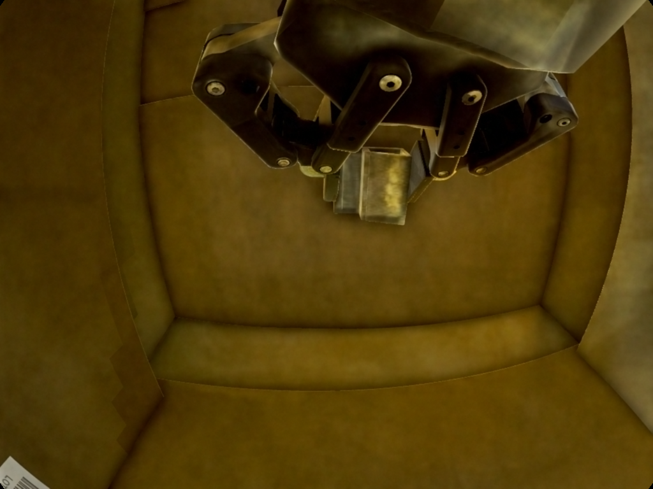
- What margin of depth does the spot at 608,106 have over the spot at 73,118?
- 4.4 centimetres
- Looking at this photo, what's the depth of the spot at 86,269?
- 8.6 centimetres
- I'd like the distance from the camera to the spot at 494,106.
- 7.3 centimetres
- Tell me how far into the scene the spot at 536,378 sits, measured from the camera.
- 13.9 centimetres
